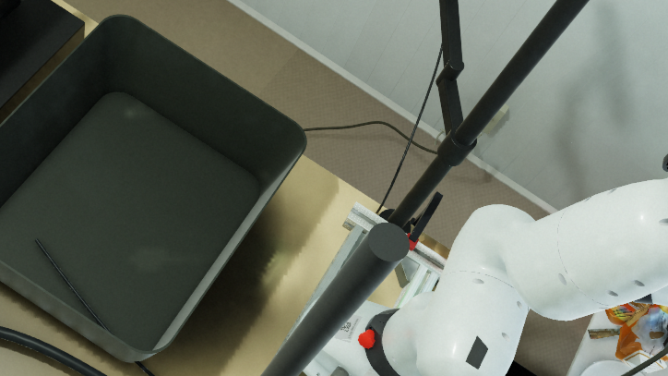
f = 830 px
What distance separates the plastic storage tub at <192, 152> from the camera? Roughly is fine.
1.4 metres.
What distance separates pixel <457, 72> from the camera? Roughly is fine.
1.3 metres.
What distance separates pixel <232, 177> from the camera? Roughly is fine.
1.4 metres.
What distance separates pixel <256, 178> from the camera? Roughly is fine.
1.4 metres.
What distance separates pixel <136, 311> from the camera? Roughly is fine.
1.3 metres.
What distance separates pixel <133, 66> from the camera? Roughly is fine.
1.4 metres.
